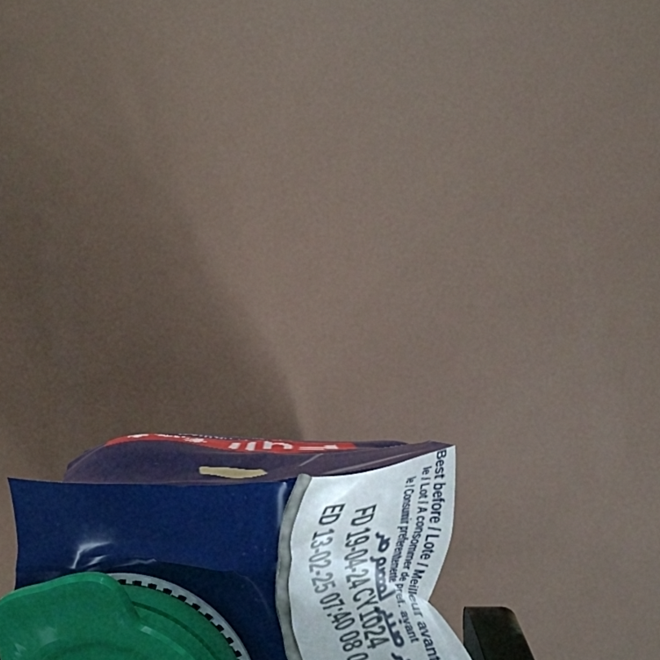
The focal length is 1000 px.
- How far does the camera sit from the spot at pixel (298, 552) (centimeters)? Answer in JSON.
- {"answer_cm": 12.6}
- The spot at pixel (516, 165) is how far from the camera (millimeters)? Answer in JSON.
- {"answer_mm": 399}
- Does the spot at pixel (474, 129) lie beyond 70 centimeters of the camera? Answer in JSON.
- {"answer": false}
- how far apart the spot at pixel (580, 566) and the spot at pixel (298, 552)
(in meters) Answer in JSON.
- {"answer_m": 0.287}
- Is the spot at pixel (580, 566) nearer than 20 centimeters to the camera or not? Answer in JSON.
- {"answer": false}
